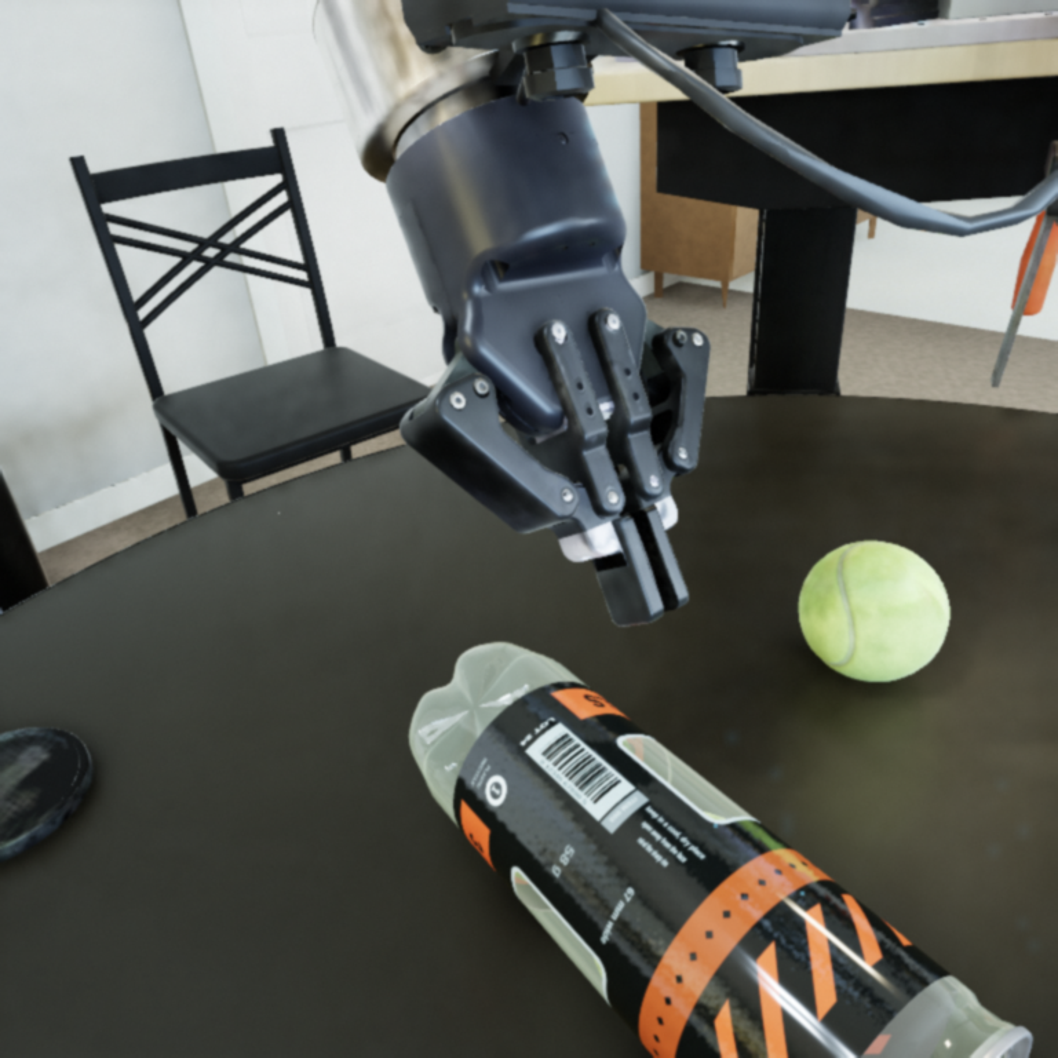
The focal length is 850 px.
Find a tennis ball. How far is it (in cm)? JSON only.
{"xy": [843, 616], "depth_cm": 38.2}
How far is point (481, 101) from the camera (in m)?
0.27
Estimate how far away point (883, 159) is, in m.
0.66
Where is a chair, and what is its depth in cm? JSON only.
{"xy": [307, 424], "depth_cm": 150.7}
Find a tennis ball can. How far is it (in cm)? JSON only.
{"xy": [703, 875], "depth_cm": 24.4}
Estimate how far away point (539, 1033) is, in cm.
28.2
